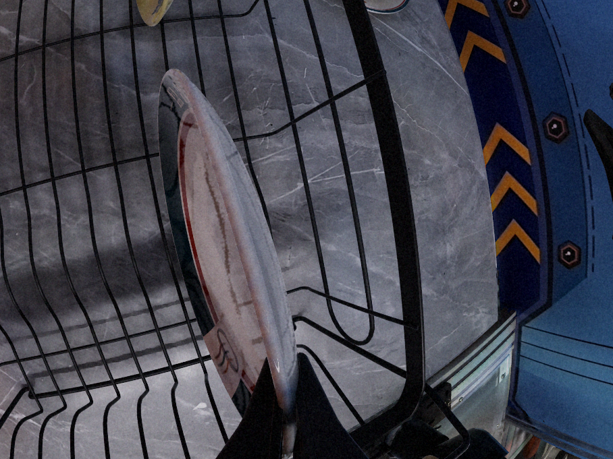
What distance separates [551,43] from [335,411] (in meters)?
0.57

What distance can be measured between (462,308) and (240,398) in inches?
14.56

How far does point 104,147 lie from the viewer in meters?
0.22

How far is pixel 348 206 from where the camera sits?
0.32m

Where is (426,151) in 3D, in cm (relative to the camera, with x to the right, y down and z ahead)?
(14.8, -9.5, 37.0)

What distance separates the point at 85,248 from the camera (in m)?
0.22

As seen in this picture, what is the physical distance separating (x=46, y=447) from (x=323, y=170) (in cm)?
40.6

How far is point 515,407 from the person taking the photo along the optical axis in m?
0.54

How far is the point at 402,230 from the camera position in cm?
15.9

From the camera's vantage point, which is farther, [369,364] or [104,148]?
[369,364]

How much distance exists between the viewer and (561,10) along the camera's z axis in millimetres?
274

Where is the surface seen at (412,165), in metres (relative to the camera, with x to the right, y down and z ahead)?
(0.125, -0.074, 0.359)

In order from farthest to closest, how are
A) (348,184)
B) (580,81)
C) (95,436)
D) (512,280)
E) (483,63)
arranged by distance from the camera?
(512,280)
(483,63)
(580,81)
(95,436)
(348,184)

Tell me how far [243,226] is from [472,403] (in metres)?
0.60

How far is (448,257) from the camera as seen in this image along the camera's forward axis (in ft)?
1.31

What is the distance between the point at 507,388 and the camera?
1.720ft

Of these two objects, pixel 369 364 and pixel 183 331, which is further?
pixel 369 364
